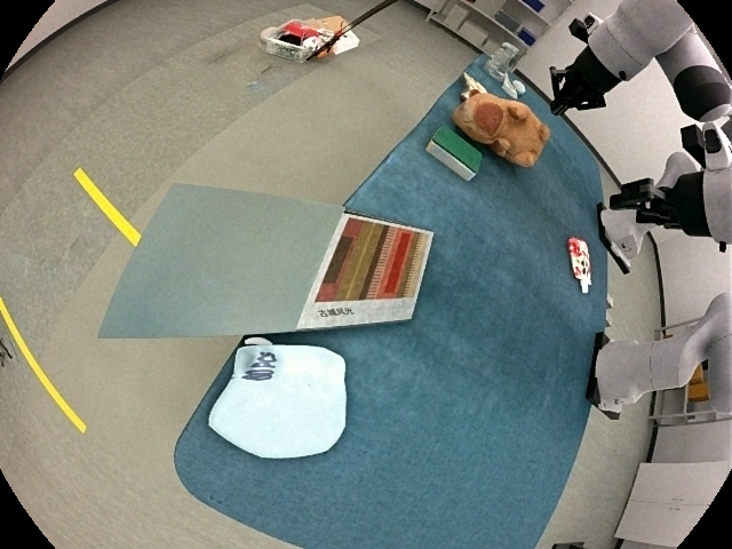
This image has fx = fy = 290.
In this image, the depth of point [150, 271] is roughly 26.5cm.
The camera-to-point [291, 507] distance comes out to 25.5cm.
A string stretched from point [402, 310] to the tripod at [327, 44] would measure 178.2cm.
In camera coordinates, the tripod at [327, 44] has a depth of 134.2cm.
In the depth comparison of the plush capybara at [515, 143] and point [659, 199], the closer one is point [659, 199].
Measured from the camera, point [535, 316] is 47.1cm away.
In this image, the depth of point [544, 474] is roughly 38.1cm.
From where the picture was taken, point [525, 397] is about 41.1cm away.
